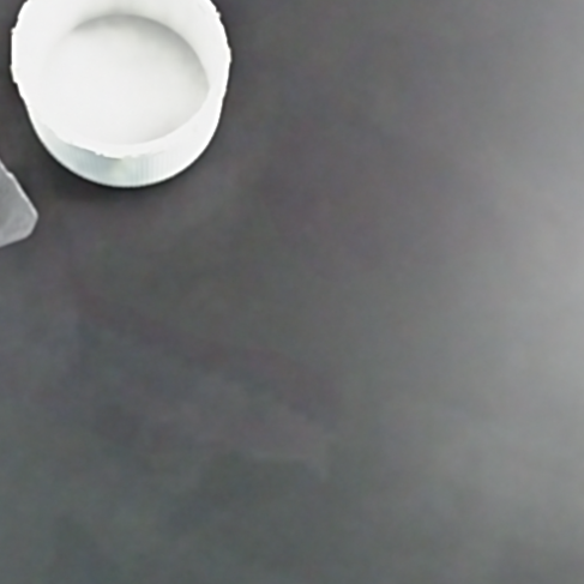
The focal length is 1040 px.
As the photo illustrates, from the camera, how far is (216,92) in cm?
15.0

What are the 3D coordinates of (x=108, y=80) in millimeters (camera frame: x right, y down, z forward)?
(-29, -33, 165)

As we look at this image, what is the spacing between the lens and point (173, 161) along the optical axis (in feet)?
0.514

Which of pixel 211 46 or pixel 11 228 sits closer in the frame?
pixel 11 228

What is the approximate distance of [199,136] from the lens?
15.5 cm

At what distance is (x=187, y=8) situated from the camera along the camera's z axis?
0.517 feet

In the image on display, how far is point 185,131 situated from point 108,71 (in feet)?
0.079

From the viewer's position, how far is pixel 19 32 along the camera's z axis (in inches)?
5.84

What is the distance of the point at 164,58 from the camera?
167 mm

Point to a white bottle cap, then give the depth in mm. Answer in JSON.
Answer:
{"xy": [142, 85], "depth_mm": 166}

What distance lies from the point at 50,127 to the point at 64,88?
0.065 feet

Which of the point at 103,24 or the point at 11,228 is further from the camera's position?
the point at 103,24

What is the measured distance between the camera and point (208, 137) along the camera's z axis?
163mm

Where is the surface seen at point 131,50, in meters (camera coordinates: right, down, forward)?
(-0.025, -0.038, 0.166)

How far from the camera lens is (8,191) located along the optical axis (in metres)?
0.113
